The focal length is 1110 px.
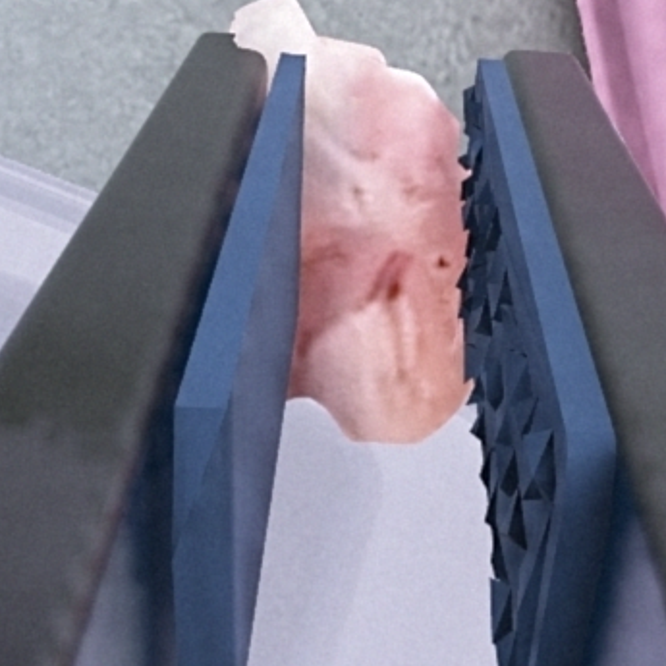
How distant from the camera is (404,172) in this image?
0.09 m

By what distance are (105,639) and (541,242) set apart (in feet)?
0.10

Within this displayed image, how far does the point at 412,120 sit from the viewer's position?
3.34 inches

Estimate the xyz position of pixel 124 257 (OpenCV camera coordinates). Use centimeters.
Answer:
(-1.0, -0.4, 5.4)

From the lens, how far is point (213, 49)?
84 millimetres

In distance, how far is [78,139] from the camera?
0.655 feet

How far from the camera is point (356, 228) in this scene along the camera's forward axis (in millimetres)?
85

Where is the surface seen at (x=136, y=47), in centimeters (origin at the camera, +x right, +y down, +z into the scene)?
(-3.5, -5.1, 19.8)

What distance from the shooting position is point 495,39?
0.629 feet

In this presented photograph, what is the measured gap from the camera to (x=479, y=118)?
82mm

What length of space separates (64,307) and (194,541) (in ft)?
0.04

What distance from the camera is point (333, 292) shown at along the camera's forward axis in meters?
0.09

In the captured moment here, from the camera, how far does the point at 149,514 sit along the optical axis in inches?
1.75

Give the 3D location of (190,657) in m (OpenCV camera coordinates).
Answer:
(-0.006, 0.014, 0.048)
